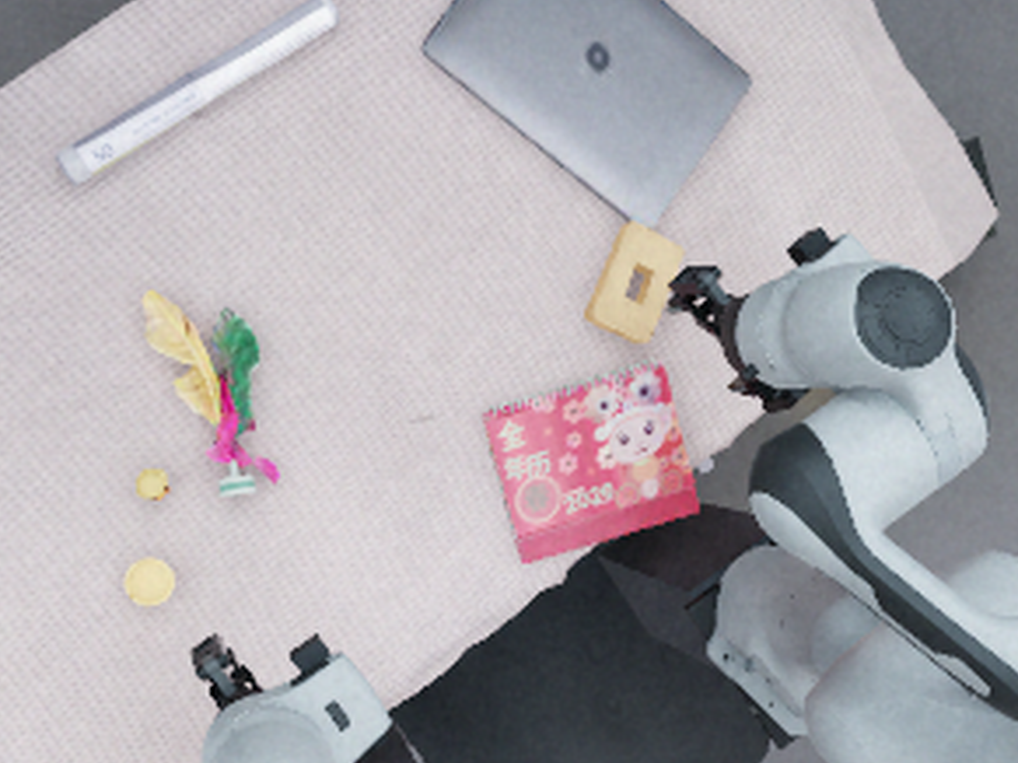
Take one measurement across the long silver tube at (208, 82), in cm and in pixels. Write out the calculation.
True size: about 32.0 cm
Endpoints: (63, 171), (335, 5)
Apparent size = sqrt((335 - 63)^2 + (171 - 5)^2) = 319 px
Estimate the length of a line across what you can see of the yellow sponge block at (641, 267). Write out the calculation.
True size: about 11.9 cm
Endpoints: (614, 332), (657, 231)
Apparent size = sqrt((657 - 614)^2 + (332 - 231)^2) = 110 px
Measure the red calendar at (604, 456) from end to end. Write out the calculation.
True size: about 21.4 cm
Endpoints: (500, 486), (682, 434)
Apparent size = sqrt((682 - 500)^2 + (486 - 434)^2) = 189 px
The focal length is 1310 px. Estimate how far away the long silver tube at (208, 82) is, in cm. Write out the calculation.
Distance from the camera = focal length * true size / apparent size = 1310 * 32.0 / 319 = 131.4 cm
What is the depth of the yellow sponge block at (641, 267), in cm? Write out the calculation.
Distance from the camera = focal length * true size / apparent size = 1310 * 11.9 / 110 = 141.7 cm
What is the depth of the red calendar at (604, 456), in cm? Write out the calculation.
Distance from the camera = focal length * true size / apparent size = 1310 * 21.4 / 189 = 148.3 cm
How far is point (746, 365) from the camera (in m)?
1.025
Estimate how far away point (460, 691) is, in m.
2.001
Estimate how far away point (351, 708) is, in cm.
90.2
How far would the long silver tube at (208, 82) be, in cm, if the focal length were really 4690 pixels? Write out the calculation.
Distance from the camera = focal length * true size / apparent size = 4690 * 32.0 / 319 = 470.5 cm
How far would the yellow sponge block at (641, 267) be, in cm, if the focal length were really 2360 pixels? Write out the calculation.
Distance from the camera = focal length * true size / apparent size = 2360 * 11.9 / 110 = 255.3 cm
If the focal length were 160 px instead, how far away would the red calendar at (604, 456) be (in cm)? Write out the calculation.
Distance from the camera = focal length * true size / apparent size = 160 * 21.4 / 189 = 18.1 cm
